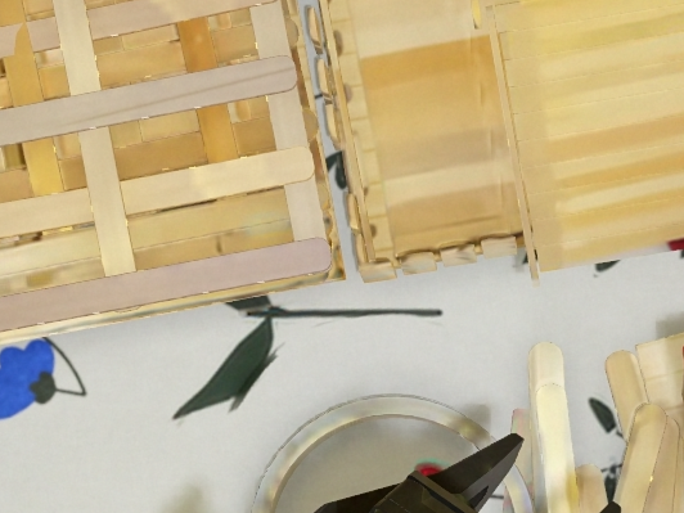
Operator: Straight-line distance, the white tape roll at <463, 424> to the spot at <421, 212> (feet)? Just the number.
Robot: 0.2
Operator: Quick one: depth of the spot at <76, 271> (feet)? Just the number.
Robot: 4.1
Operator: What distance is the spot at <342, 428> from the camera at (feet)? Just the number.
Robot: 4.1
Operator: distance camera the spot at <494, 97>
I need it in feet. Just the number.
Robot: 4.2
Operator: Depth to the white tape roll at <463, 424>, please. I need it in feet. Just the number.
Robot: 4.1
